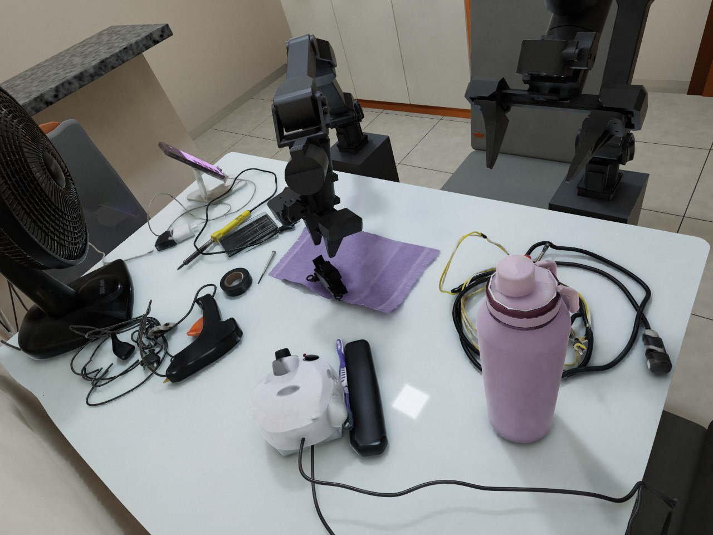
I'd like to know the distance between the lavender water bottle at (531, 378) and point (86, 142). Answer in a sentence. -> That's roughly 151.1 cm.
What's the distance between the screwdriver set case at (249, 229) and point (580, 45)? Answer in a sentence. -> That's roughly 78.8 cm.
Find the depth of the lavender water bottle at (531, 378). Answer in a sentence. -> Its depth is about 46.5 cm.
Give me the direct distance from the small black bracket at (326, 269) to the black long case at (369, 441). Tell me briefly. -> Somewhere around 31.7 cm.
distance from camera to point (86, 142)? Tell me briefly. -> Looks like 143.4 cm.
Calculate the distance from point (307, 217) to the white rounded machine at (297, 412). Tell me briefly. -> Best guess: 34.3 cm.
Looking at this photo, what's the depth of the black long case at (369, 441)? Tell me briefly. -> Roughly 61.9 cm.
